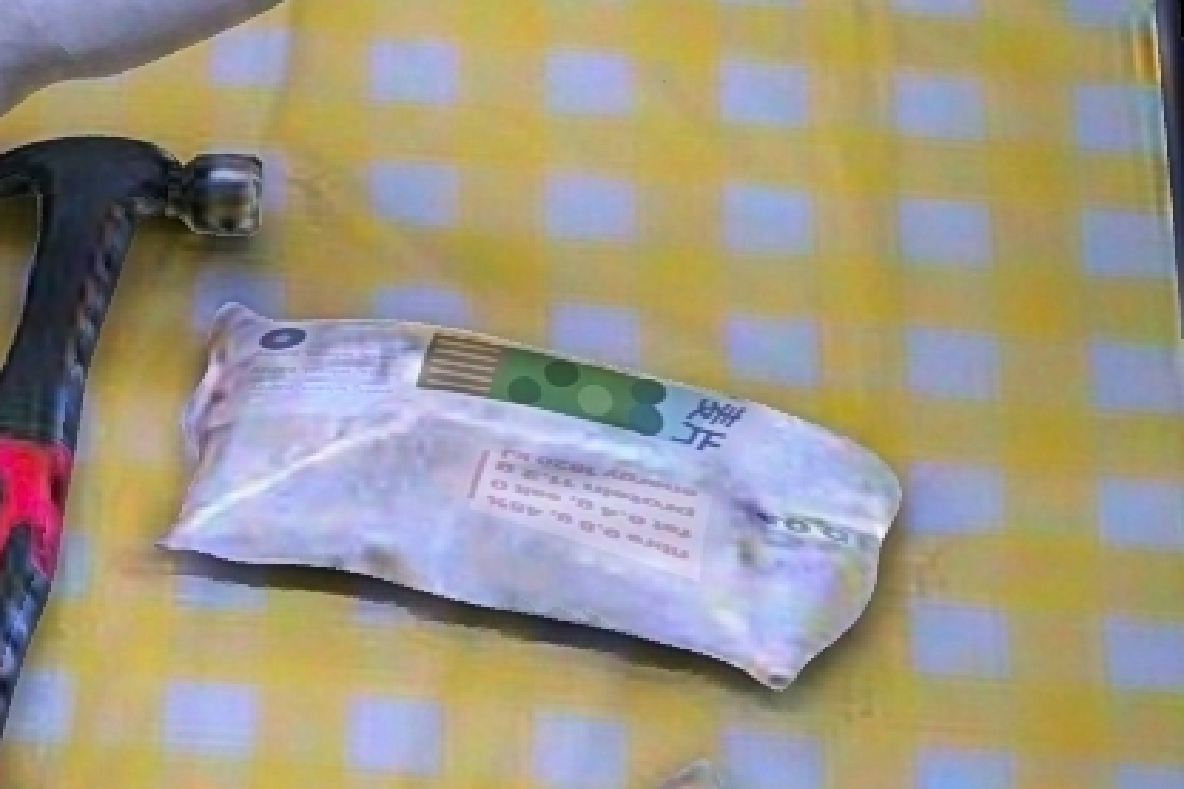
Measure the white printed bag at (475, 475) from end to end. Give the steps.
Physical size ≈ 21.3 cm
Opposite edges: (185, 409), (876, 568)
Size in the image = √((876 - 185)² + (568 - 409)²) = 709 px
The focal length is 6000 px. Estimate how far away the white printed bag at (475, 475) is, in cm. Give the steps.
Depth = focal length · physical size / size in the image = 6000 · 21.3 / 709 = 180.3 cm
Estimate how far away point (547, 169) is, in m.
1.915
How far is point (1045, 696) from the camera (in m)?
1.785
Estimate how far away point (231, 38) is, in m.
1.945
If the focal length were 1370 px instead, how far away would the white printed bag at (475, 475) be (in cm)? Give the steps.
Depth = focal length · physical size / size in the image = 1370 · 21.3 / 709 = 41.2 cm
